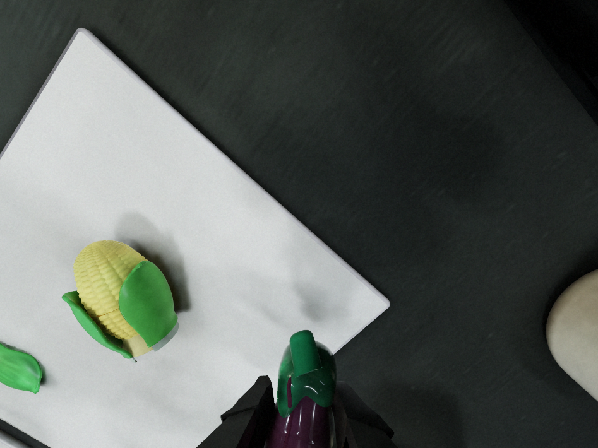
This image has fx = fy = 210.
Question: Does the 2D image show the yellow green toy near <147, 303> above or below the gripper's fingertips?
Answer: Above

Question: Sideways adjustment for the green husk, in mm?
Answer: Left 239 mm

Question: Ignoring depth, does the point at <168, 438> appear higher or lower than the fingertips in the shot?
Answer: Lower

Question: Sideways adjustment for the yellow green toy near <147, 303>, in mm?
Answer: Left 98 mm

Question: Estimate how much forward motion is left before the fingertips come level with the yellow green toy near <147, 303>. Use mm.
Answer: Approx. 5 mm

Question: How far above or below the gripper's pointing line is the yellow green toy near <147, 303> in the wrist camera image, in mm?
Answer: Up 44 mm

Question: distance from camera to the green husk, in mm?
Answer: Approx. 168 mm

